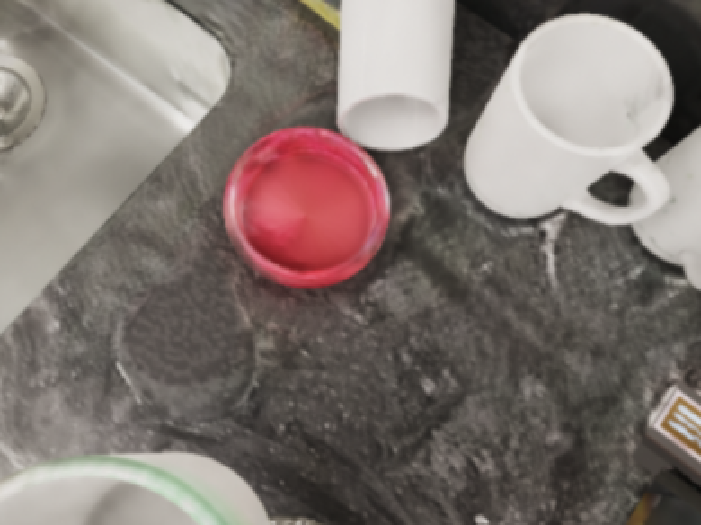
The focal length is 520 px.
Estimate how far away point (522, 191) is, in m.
0.299
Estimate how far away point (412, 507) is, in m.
0.302
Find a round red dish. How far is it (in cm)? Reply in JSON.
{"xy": [286, 184], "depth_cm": 33.5}
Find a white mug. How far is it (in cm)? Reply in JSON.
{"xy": [527, 150], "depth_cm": 26.7}
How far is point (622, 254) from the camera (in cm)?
33.4
